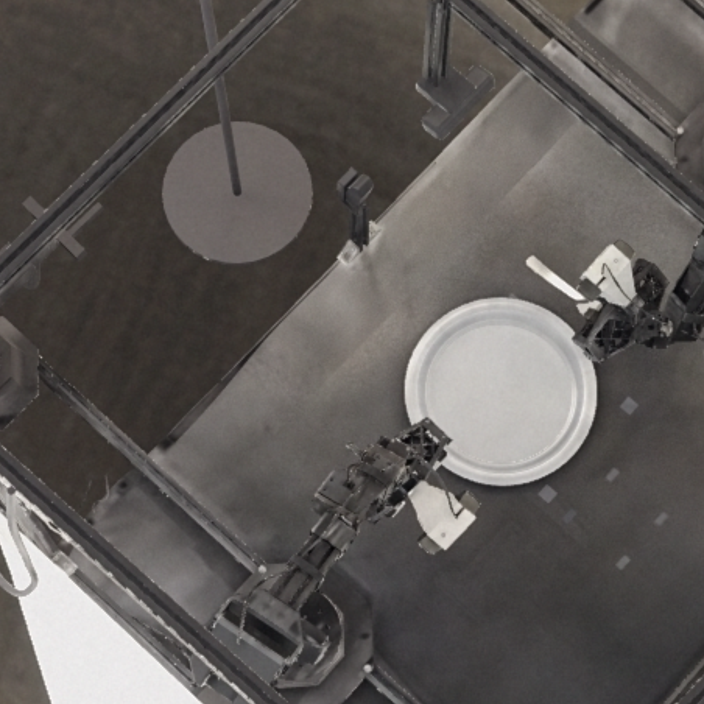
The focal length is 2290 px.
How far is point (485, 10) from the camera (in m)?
2.171
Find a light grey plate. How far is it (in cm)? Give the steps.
Location: (503, 387)
Edges: (445, 316), (560, 466)
Apparent size = √((560 - 445)² + (466 - 316)²) = 189 px
Actual size ≈ 26.1 cm
Depth = focal length × actual size / apparent size = 2290 × 26.1 / 189 = 316.2 cm
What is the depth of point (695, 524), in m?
3.110
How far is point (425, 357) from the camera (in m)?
3.138
